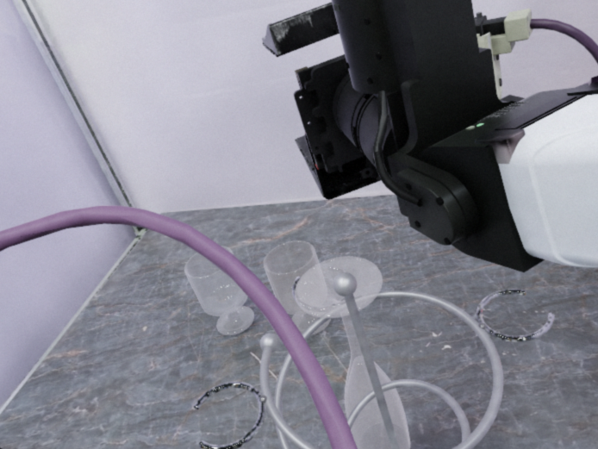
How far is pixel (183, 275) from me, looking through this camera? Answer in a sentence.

The camera depth at pixel (183, 275) is 0.922 m.

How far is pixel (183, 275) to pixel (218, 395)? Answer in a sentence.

Pixel (183, 275) and pixel (218, 395) sit about 0.290 m from each other.

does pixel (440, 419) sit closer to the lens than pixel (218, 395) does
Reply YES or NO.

YES

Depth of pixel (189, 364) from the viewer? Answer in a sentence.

The camera is separated from pixel (189, 364) by 0.741 m.

